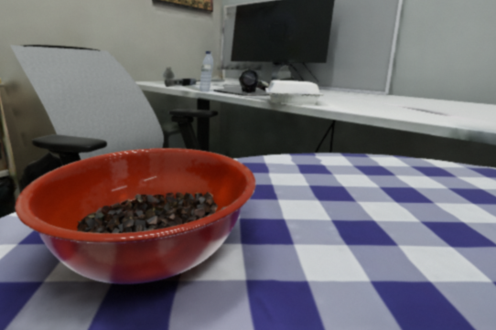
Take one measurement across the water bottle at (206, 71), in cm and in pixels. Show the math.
True size ≈ 18.2 cm
Edge pixels: (204, 92), (208, 51)
Size in the image = sqrt((208 - 204)^2 + (92 - 51)^2) = 41 px
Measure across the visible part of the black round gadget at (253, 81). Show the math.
True size ≈ 9.9 cm
Edge pixels: (251, 69), (255, 91)
Size in the image = sqrt((255 - 251)^2 + (91 - 69)^2) = 22 px
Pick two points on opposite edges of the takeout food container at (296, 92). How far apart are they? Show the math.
True size ≈ 20.0 cm
Edge pixels: (266, 91), (321, 93)
Size in the image = sqrt((321 - 266)^2 + (93 - 91)^2) = 55 px
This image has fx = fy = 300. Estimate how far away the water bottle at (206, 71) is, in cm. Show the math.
Depth = focal length * true size / size in the image = 300 * 18.2 / 41 = 133.2 cm
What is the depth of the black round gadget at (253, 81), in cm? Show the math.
Depth = focal length * true size / size in the image = 300 * 9.9 / 22 = 135.0 cm
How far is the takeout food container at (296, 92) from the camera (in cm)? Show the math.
Depth = focal length * true size / size in the image = 300 * 20.0 / 55 = 109.1 cm
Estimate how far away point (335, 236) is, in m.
0.258
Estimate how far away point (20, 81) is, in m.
1.368
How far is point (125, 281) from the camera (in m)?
0.175
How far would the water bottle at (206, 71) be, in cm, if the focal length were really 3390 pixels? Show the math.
Depth = focal length * true size / size in the image = 3390 * 18.2 / 41 = 1504.8 cm
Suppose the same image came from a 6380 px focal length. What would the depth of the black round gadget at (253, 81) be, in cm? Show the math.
Depth = focal length * true size / size in the image = 6380 * 9.9 / 22 = 2871.0 cm
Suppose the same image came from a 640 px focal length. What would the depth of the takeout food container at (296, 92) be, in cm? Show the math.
Depth = focal length * true size / size in the image = 640 * 20.0 / 55 = 232.7 cm
